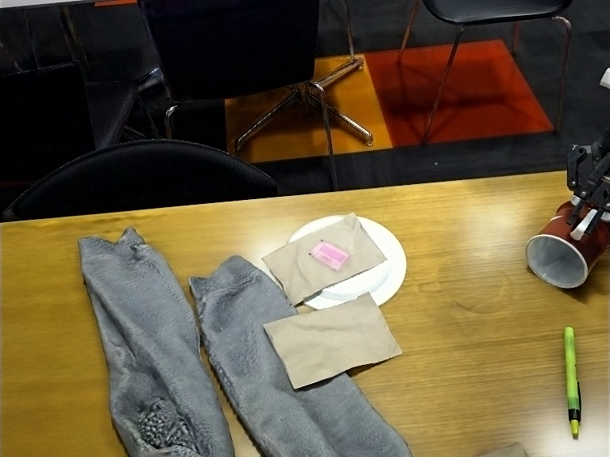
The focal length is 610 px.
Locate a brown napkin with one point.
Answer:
[323, 345]

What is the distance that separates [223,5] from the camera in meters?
1.457

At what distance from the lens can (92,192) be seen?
1.101m

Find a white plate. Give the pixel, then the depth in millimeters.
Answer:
[388, 272], 904 millimeters

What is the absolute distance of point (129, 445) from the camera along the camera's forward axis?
0.731m

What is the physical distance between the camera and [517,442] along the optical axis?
0.737m

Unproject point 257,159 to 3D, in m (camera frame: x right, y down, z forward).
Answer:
(-0.172, -0.253, 2.226)

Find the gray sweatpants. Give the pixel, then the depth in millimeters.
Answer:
(290, 424), 735 millimeters

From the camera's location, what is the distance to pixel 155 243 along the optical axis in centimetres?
97.1

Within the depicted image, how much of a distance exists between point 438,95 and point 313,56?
59.6cm

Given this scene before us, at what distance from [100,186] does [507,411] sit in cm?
76.7

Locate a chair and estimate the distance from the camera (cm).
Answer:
(523,13), 198.3 cm

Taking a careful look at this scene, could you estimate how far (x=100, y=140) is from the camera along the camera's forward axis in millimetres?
1641

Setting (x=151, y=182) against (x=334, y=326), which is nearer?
(x=334, y=326)

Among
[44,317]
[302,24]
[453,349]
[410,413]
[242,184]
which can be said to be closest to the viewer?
[410,413]

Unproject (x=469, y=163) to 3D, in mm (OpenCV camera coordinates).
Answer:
(584, -229, 2169)

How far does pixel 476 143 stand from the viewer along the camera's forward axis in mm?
2238

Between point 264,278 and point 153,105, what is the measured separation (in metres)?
1.756

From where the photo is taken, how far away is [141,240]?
0.955 metres

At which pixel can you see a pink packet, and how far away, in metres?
(332, 259), 0.913 metres

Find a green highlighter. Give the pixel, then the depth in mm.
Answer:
(571, 385), 772 mm

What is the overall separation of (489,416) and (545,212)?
37.4cm

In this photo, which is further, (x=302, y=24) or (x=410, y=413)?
(x=302, y=24)
